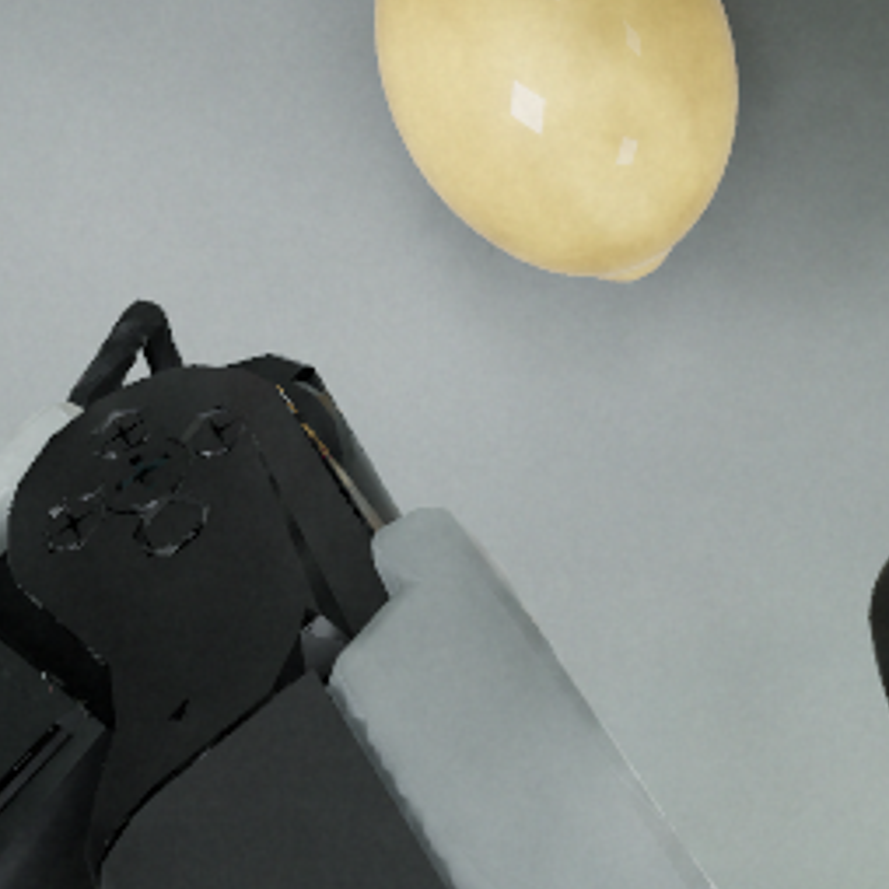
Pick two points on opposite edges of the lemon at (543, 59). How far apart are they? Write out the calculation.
Actual span ≈ 6.4 cm
Edge pixels: (378, 59), (734, 59)
Span in the image = 734 − 378 = 356 px
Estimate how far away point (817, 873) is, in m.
0.384
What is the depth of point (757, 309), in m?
0.249
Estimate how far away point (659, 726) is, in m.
0.337
